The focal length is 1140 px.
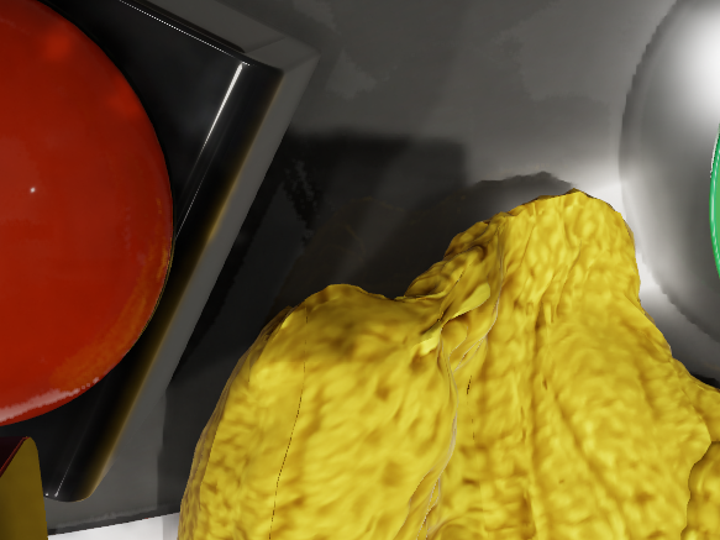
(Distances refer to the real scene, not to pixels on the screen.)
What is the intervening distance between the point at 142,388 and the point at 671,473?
0.131 m

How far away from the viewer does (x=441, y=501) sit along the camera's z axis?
0.923ft

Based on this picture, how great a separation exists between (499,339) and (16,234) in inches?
5.03

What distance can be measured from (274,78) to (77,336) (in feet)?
0.205

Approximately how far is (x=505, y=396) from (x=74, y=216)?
124mm

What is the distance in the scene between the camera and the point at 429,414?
248 mm

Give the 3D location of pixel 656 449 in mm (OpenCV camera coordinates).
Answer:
(73, 44, 279)

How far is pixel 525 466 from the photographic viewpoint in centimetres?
27.9

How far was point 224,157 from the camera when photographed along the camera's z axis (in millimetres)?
227

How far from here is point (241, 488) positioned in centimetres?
24.7

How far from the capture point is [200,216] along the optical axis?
23.0 cm

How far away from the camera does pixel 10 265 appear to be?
197 mm

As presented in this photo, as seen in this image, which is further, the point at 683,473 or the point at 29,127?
the point at 683,473

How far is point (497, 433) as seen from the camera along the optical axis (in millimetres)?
282

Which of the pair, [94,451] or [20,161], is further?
[94,451]

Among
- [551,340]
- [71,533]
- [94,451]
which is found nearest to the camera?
[94,451]

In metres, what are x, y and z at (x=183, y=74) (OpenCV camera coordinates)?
(-0.034, -0.037, 0.221)

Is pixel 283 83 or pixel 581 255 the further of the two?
pixel 581 255

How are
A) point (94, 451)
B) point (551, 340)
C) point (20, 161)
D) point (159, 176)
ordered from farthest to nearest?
point (551, 340)
point (94, 451)
point (159, 176)
point (20, 161)

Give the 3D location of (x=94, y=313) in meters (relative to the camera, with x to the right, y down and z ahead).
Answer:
(-0.049, 0.008, 0.211)

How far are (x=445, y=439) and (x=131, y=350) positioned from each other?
0.071 metres

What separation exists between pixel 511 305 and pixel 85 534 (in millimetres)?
142

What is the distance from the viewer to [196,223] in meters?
0.231
